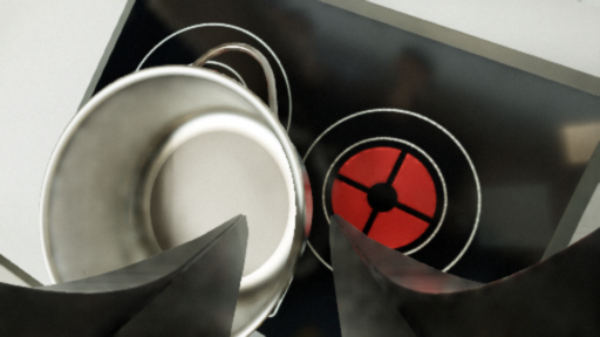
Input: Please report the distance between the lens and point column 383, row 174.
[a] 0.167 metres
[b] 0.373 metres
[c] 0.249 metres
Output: a
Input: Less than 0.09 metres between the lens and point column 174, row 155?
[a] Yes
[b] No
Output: b
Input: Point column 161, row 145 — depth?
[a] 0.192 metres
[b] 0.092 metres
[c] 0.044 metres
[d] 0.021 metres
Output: a
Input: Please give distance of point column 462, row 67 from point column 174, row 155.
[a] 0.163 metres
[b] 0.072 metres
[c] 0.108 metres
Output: a
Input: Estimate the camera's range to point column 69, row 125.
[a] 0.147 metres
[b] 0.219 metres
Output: a
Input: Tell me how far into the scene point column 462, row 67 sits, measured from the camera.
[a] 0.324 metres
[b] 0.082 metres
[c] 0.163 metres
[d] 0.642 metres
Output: c
